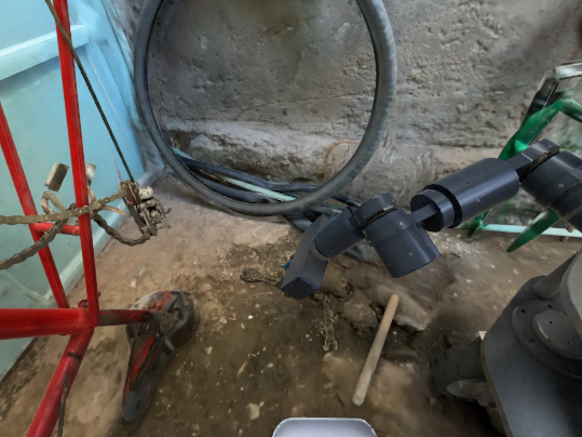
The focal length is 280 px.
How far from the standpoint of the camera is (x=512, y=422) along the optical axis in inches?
12.62

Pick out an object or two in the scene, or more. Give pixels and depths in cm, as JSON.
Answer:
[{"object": "thin wire", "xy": [85, 78], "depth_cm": 27.1}]

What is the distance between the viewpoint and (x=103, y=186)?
75.9cm

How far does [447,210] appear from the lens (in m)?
0.399

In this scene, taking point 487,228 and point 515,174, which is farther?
point 487,228

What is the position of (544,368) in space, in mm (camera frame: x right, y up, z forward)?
(297, -175, 359)

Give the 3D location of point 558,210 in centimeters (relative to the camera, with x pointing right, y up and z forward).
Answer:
(38.9, 1.3, 43.8)

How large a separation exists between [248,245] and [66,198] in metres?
0.475

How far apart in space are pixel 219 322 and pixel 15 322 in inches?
16.32

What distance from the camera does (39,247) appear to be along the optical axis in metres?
0.274

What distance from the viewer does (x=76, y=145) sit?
0.912ft

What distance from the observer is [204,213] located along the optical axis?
33.94 inches

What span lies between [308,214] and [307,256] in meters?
0.372

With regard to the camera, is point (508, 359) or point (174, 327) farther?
point (174, 327)

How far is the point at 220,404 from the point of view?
0.529m

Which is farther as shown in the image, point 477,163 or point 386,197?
point 477,163

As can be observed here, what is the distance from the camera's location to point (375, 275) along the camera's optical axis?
736mm

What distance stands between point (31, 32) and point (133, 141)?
1.138 ft
